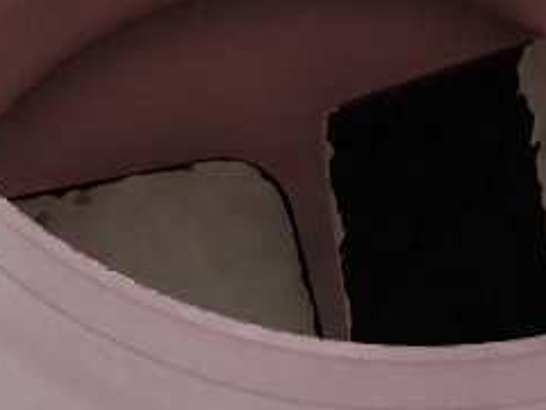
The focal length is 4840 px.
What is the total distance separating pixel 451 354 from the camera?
383 millimetres

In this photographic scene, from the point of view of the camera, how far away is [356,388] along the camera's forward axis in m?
0.388

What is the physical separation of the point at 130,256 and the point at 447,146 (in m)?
0.037

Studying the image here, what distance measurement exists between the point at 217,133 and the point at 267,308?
0.130ft

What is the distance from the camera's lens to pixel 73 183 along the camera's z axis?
1.788 ft

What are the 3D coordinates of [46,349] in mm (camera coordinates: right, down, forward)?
(-19, 12, 406)

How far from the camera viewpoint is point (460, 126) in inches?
19.78

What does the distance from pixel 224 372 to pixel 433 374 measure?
0.058ft

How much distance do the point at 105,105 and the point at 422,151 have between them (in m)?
0.057

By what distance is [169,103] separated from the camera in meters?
0.549

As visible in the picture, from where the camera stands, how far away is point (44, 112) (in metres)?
0.548

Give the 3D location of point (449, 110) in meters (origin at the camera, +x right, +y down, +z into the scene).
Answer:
(0.018, -0.010, 0.504)

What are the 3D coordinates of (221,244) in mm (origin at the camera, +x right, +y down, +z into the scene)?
(-5, 4, 516)

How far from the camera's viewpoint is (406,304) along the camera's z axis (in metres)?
0.500

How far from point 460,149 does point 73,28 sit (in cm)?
6.1

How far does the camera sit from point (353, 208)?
506mm

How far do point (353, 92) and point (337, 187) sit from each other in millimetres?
44

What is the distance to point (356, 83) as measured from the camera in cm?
55.1
